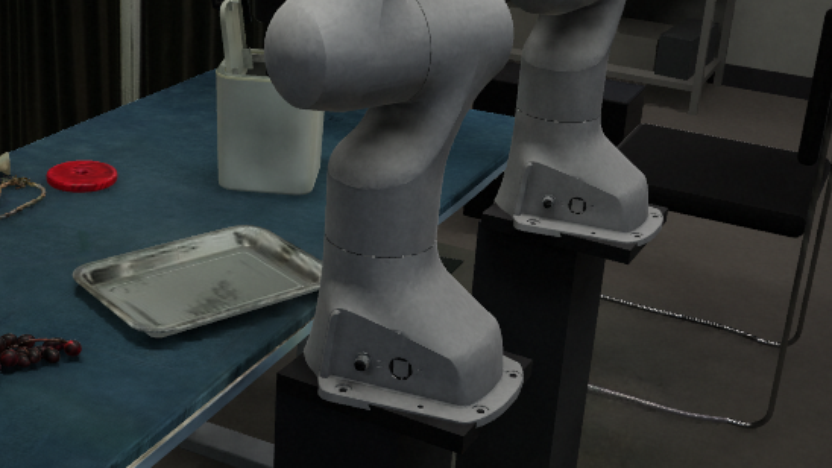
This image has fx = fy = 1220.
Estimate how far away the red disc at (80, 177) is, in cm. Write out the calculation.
Actual size ~ 9.3 cm
Endpoints: (47, 177), (116, 177)
Size in the image = 116 - 47 = 69 px
Depth = focal length * actual size / size in the image = 1220 * 9.3 / 69 = 164.4 cm
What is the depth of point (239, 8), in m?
1.720
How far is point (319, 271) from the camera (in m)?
1.432
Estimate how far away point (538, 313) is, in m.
1.636
